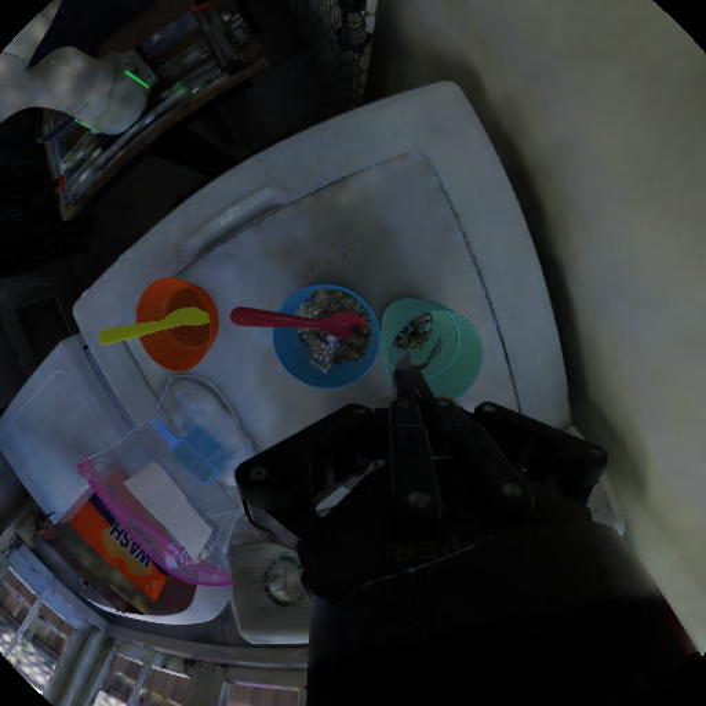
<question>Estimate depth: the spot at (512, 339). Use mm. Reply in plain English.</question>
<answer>The camera sees the spot at (512, 339) at a depth of 403 millimetres.</answer>
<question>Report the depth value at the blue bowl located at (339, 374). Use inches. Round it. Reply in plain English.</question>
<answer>The camera is separated from the blue bowl located at (339, 374) by 15 inches.</answer>
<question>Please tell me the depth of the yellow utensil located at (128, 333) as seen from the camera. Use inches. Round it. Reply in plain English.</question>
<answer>Seen from the camera, the yellow utensil located at (128, 333) lies at a depth of 13 inches.</answer>
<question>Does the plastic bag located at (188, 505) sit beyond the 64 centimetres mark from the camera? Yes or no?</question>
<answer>No.</answer>
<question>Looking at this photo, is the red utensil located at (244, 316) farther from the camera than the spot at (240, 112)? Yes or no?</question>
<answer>No.</answer>
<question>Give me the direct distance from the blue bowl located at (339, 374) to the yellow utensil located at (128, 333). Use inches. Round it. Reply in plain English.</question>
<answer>Measured point to point, the blue bowl located at (339, 374) and the yellow utensil located at (128, 333) are 11 inches apart.</answer>
